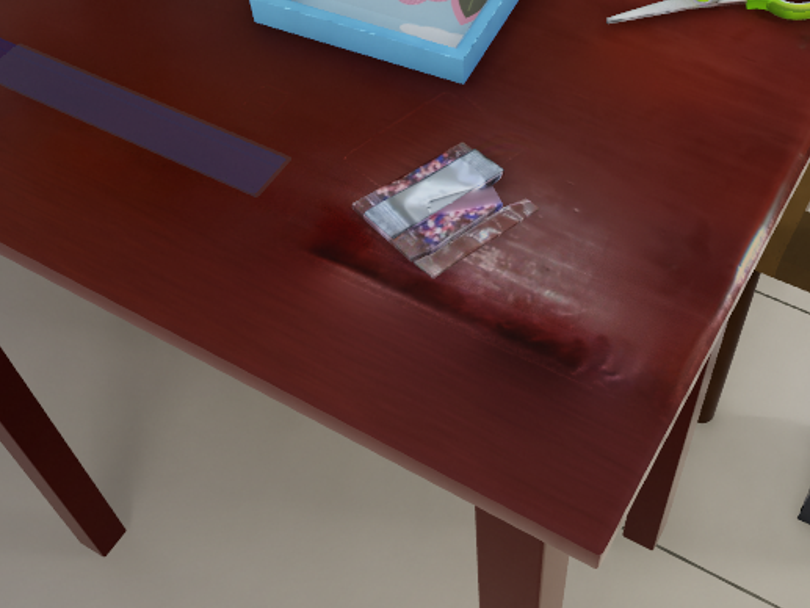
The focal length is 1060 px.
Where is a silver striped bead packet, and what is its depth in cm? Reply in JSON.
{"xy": [395, 209], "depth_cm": 53.5}
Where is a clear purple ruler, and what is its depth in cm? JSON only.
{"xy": [25, 61], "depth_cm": 61.1}
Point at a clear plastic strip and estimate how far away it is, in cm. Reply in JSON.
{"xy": [484, 237], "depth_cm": 52.7}
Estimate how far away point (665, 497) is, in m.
1.115
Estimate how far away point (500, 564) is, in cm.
56.1
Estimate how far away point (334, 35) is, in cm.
61.0
